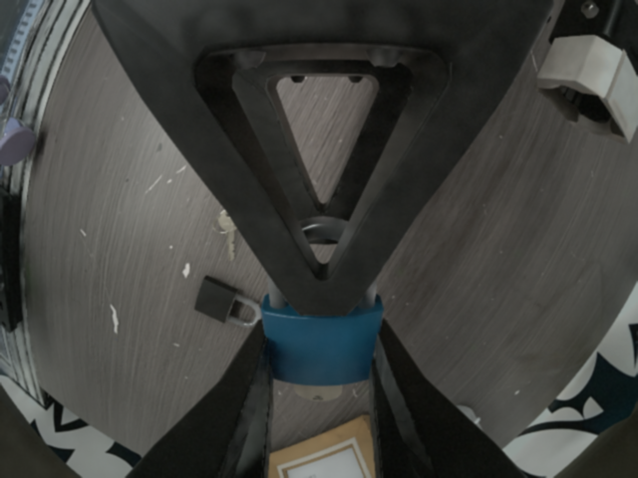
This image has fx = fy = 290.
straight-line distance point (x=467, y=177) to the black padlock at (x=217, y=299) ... 209 millimeters.
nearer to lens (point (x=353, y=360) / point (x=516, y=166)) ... Point (x=353, y=360).
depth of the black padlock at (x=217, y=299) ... 210 millimeters.
